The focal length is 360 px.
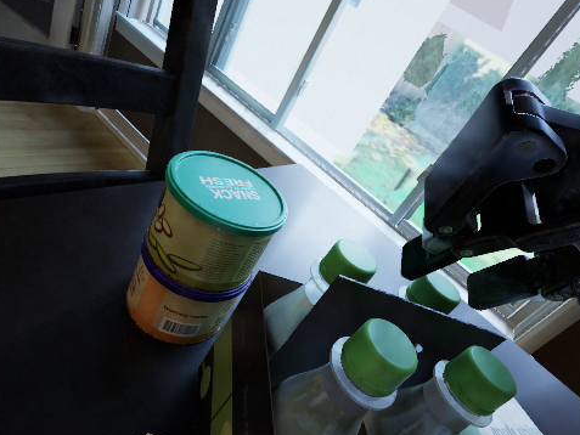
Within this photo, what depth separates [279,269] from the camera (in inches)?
16.30

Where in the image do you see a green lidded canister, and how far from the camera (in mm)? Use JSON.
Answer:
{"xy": [198, 255], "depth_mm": 231}

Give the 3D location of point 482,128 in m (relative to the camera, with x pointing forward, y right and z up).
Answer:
(0.120, 0.064, 0.030)

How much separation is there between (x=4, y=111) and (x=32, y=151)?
29.9 centimetres

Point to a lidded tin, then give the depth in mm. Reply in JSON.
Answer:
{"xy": [164, 311], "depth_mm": 259}

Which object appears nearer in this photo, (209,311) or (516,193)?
(516,193)

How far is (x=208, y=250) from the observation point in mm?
228

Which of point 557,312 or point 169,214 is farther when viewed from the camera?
point 557,312

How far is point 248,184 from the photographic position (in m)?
0.267

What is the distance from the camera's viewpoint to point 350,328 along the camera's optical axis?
171mm

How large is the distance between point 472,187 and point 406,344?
0.066m

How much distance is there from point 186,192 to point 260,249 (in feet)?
0.212

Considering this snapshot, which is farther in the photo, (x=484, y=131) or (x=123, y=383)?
(x=123, y=383)

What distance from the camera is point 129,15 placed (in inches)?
67.91

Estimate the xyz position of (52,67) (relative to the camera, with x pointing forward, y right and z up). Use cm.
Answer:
(33.5, -21.5, 13.6)

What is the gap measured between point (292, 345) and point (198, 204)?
0.098 m

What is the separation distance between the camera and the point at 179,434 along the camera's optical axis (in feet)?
0.760

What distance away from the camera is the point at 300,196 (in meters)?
0.589

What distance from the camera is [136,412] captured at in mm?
230
